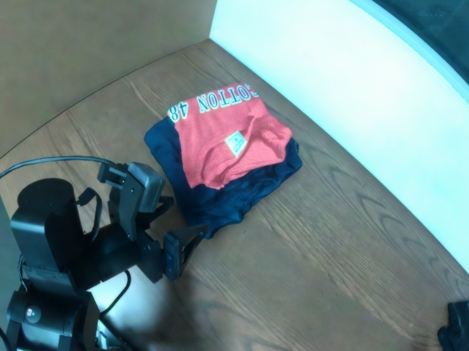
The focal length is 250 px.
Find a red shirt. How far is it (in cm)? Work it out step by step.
Pixel: (207, 130)
Edges: (181, 152), (277, 118)
Apparent size = √((277 − 181)² + (152 − 118)²) = 102 px
True size ≈ 18.8 cm
Depth = focal length × true size ÷ apparent size = 250 × 18.8 ÷ 102 = 46.1 cm
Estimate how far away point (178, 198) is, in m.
0.464
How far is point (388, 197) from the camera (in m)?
0.702
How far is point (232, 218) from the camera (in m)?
0.485
